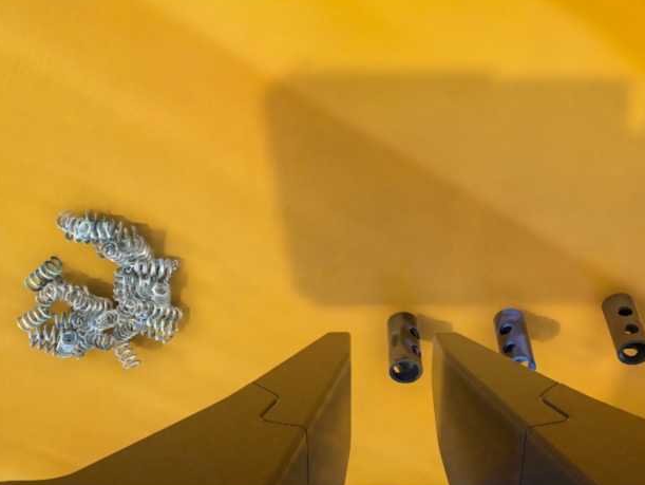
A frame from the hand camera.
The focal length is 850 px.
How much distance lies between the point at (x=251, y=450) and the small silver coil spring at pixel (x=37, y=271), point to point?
Approx. 6 in
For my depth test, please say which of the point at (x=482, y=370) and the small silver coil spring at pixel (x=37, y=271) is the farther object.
The small silver coil spring at pixel (x=37, y=271)
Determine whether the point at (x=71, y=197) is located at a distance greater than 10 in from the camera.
No
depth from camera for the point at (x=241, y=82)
Approx. 7 in
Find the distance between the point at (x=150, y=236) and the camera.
Approx. 8 in
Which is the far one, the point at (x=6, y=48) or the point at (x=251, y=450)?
The point at (x=6, y=48)
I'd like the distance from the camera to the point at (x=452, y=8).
Approx. 7 in
